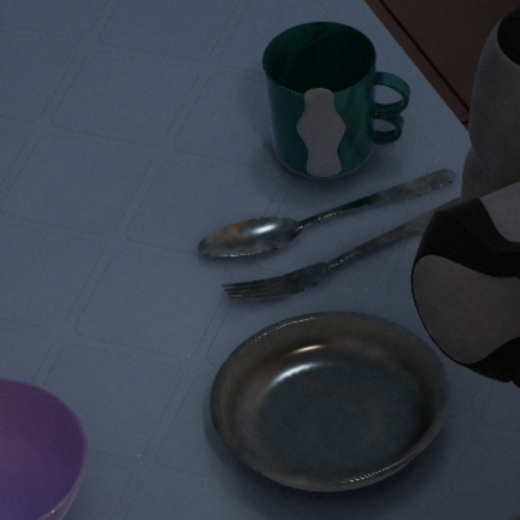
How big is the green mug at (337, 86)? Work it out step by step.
Physical size ≈ 11.5 cm
Edges: (329, 21), (348, 173)
Apparent size = sqrt((348 - 329)^2 + (173 - 21)^2) = 153 px
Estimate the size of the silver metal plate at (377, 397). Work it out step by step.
Physical size ≈ 16.7 cm
Edges: (210, 400), (449, 400)
Apparent size = 449 - 210 = 239 px
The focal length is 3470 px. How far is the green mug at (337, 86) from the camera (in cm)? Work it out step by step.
Depth = focal length * physical size / apparent size = 3470 * 11.5 / 153 = 260.8 cm
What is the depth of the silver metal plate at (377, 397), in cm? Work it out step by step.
Depth = focal length * physical size / apparent size = 3470 * 16.7 / 239 = 242.5 cm
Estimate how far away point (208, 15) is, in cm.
279.0
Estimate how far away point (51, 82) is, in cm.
275.1
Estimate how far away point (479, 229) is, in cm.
185.1
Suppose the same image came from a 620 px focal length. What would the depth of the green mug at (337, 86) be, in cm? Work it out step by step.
Depth = focal length * physical size / apparent size = 620 * 11.5 / 153 = 46.6 cm
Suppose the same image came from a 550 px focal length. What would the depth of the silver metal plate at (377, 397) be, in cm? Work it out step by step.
Depth = focal length * physical size / apparent size = 550 * 16.7 / 239 = 38.4 cm
